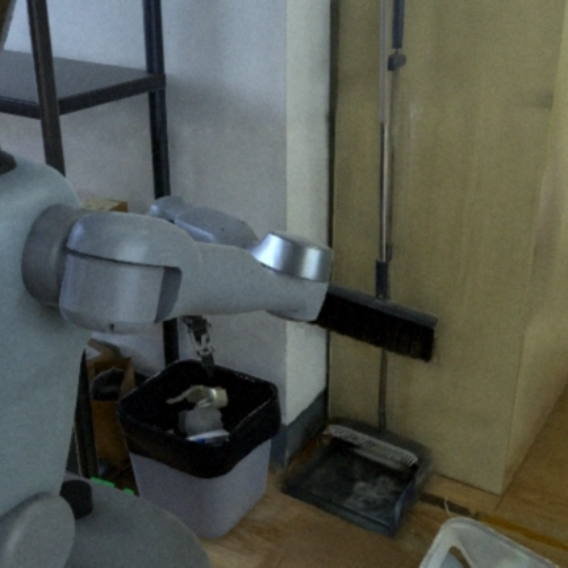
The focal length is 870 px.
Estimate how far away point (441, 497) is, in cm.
175.3
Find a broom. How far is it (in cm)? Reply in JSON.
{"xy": [414, 328], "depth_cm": 163.1}
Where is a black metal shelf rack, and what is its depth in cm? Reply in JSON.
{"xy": [24, 95], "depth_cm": 139.0}
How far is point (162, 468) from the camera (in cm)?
159.0
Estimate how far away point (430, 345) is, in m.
1.641
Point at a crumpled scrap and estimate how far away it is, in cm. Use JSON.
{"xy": [197, 425], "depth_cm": 165.1}
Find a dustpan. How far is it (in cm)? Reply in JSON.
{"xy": [376, 495], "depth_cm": 175.0}
